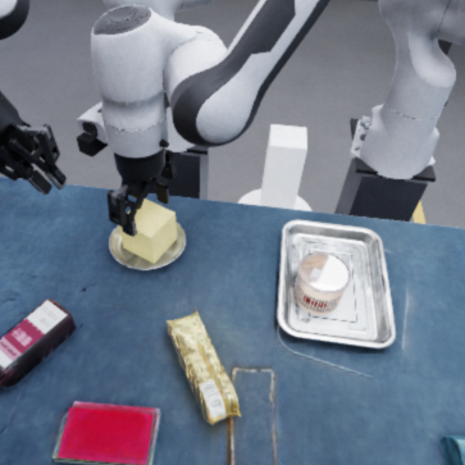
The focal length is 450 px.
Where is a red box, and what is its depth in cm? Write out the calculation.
Position in the image: (133, 442)
Edge pixels: (63, 431), (156, 439)
Size in the image = sqrt((156 - 63)^2 + (439 - 431)^2) = 93 px
Actual size: about 12.1 cm
Distance = focal length * actual size / size in the image = 450 * 12.1 / 93 = 58.5 cm
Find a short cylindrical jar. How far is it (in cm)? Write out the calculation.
Position in the image: (308, 297)
Edge pixels: (293, 289), (337, 305)
Size in the image = sqrt((337 - 293)^2 + (305 - 289)^2) = 47 px
Actual size: about 7.4 cm
Distance = focal length * actual size / size in the image = 450 * 7.4 / 47 = 70.9 cm
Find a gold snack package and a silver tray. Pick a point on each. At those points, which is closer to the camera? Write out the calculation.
Gold snack package: at (187, 328), depth: about 65.7 cm
Silver tray: at (361, 302), depth: about 74.9 cm
Depths: 65.7 < 74.9
Answer: gold snack package
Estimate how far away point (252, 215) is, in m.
0.881
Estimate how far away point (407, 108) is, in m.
0.871
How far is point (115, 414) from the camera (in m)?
0.596
